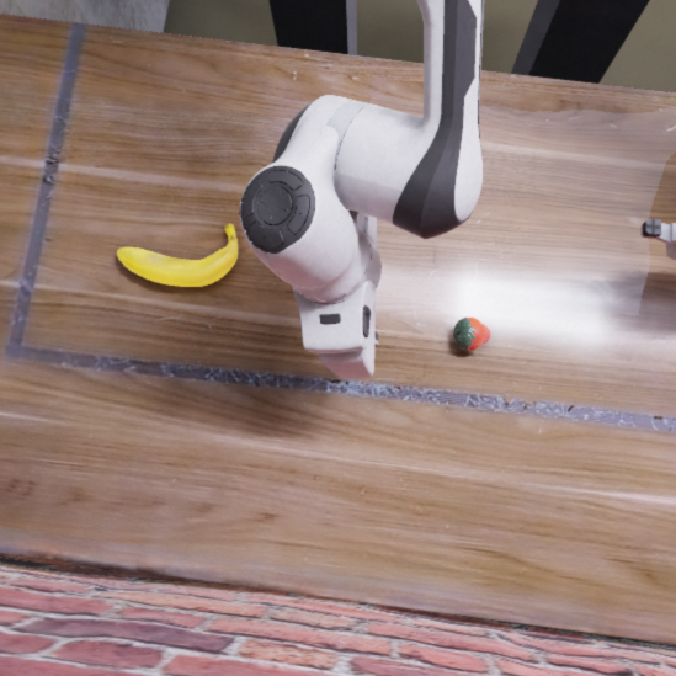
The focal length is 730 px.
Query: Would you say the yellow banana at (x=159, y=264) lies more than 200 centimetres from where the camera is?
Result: no
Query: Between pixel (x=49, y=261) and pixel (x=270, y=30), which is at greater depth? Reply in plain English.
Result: The more distant is pixel (x=270, y=30).
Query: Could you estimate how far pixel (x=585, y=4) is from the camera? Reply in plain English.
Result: Looks like 120.1 centimetres.
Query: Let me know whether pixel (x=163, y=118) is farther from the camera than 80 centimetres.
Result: yes
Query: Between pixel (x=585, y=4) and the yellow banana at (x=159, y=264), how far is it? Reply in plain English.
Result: Estimated: 83.0 centimetres.
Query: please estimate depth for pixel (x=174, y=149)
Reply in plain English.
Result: Looks like 101.8 centimetres.
